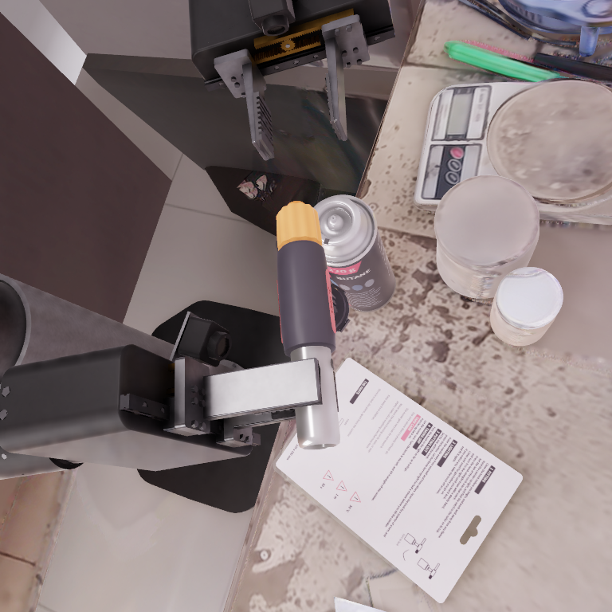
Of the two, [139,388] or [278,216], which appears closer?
[139,388]

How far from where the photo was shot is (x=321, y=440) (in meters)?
0.281

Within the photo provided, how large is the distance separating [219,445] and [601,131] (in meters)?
0.490

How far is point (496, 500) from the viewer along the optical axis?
51.5 centimetres

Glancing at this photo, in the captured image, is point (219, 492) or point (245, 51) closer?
point (245, 51)

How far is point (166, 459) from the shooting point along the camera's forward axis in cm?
35.0

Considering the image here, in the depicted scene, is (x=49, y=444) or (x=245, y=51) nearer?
(x=49, y=444)

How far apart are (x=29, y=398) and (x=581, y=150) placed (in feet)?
1.780

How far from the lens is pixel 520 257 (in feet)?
1.597

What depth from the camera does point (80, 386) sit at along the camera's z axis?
26.8 centimetres

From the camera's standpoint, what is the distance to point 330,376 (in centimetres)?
29.9

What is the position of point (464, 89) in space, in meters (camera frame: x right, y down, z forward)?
(0.181, -0.247, 0.632)

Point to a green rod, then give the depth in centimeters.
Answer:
(519, 67), 62.1 centimeters

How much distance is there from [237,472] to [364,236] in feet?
3.506

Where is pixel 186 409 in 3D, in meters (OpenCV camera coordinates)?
(-0.061, 0.053, 0.283)

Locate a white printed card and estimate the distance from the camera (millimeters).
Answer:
(395, 484), 543 millimeters

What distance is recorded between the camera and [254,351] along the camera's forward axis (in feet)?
4.799

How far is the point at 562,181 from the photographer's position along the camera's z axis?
55.6 centimetres

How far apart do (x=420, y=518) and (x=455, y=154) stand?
385 mm

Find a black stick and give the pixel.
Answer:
(523, 31)
